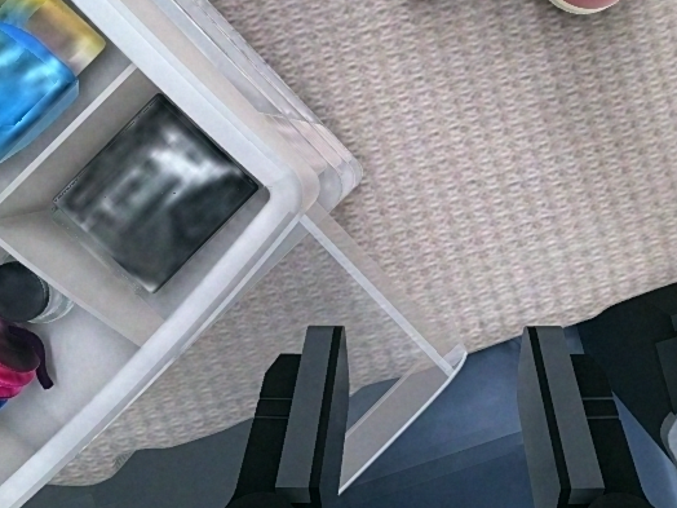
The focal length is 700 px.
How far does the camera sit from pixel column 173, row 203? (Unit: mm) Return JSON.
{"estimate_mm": 200}
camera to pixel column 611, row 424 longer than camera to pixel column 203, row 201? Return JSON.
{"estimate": false}
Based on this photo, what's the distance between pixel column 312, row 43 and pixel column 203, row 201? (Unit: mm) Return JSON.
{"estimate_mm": 210}
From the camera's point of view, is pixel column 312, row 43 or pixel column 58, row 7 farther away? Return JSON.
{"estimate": "pixel column 312, row 43"}
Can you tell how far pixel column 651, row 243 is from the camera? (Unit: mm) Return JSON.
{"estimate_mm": 381}
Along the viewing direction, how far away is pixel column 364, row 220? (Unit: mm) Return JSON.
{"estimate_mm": 395}
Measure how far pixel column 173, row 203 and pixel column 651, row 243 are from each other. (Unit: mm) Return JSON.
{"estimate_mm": 289}
